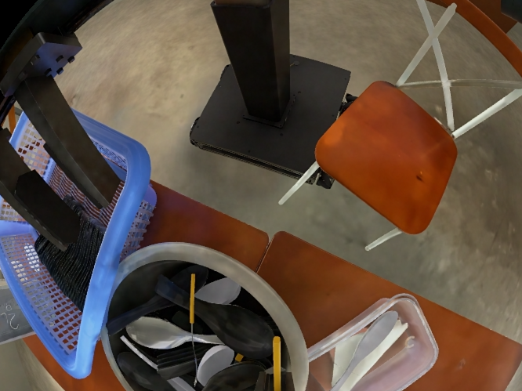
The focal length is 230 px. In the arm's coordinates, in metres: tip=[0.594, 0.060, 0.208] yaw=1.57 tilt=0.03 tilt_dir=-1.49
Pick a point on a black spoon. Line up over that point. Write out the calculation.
Black spoon: pixel (232, 325)
Going straight down, the gripper lands at: (282, 324)
Error right in the image ≈ -0.051 m
Error up in the image ≈ 0.012 m
Image right, in the arm's axes = (cos(yaw), sin(yaw)) = (cos(1.57), sin(1.57)) = (0.001, 1.000)
Image up, in the arm's axes = (-sin(yaw), cos(yaw)) = (-1.000, 0.001)
Move = error right × image right + error up × image up = -0.051 × (0.001, 1.000) + 0.012 × (-1.000, 0.001) = (-0.012, -0.051) m
Target = tip + move = (0.594, 0.060) + (-0.012, -0.051) = (0.582, 0.009) m
Length of the move = √((-0.012)² + (-0.051)²) = 0.052 m
Already lined up (within 0.02 m)? 0.052 ≥ 0.02, so no
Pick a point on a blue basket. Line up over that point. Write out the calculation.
Blue basket: pixel (135, 180)
Going straight down, the gripper lands at: (282, 324)
Error right in the image ≈ -0.137 m
Error up in the image ≈ 0.159 m
Image right, in the arm's axes = (cos(yaw), sin(yaw)) = (cos(1.57), sin(1.57)) = (0.001, 1.000)
Image up, in the arm's axes = (-sin(yaw), cos(yaw)) = (-1.000, 0.001)
Move = error right × image right + error up × image up = -0.137 × (0.001, 1.000) + 0.159 × (-1.000, 0.001) = (-0.159, -0.137) m
Target = tip + move = (0.594, 0.060) + (-0.159, -0.137) = (0.435, -0.077) m
Length of the move = √((-0.159)² + (-0.137)²) = 0.210 m
Already lined up (within 0.02 m)? 0.210 ≥ 0.02, so no
